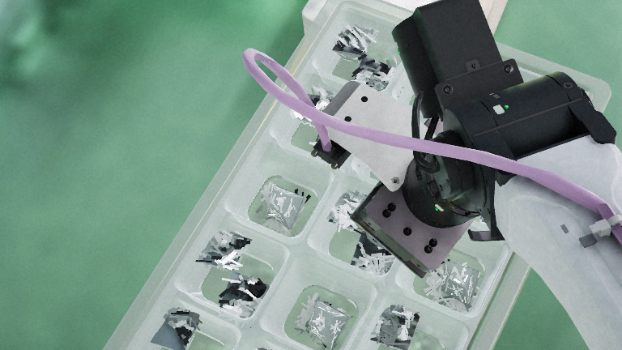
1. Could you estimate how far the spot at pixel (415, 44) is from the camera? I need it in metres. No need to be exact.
0.6
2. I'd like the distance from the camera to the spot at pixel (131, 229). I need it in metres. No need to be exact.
1.7
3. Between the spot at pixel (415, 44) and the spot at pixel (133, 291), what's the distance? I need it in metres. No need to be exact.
1.2
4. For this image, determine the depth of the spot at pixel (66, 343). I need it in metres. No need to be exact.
1.7
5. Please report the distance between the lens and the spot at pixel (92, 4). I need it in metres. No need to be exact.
2.0
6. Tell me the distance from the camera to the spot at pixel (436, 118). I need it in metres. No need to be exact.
0.6
